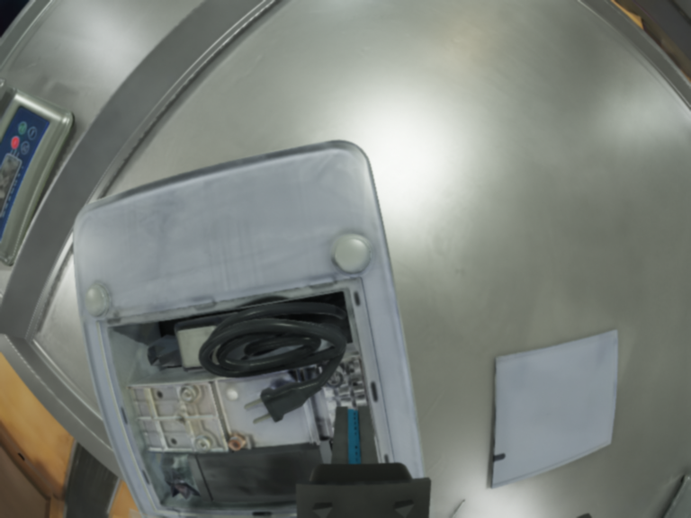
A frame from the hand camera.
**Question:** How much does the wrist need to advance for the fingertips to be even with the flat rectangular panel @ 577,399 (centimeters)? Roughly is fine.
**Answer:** 14cm or so.

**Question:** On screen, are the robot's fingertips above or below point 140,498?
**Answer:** In the photo, the robot's fingertips are above point 140,498.

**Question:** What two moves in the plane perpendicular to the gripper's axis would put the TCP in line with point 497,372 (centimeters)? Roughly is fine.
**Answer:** Move the gripper 16cm to the right and 6cm down.

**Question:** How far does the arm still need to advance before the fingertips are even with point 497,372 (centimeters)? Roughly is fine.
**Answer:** 15cm more.

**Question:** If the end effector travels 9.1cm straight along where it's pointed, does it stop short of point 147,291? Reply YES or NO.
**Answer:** NO

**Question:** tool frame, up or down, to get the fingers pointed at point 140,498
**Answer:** Move down.

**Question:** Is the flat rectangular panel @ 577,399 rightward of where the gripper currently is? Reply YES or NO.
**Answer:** YES

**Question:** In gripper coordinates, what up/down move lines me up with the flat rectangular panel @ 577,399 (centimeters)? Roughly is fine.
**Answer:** Move 11cm down.

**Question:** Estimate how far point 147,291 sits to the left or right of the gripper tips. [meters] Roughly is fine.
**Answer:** 0.14m to the left, approximately.

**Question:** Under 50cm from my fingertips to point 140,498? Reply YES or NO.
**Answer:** YES

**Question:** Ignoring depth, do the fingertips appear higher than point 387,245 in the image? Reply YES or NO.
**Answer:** NO.

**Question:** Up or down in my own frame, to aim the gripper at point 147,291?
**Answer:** Shift up.

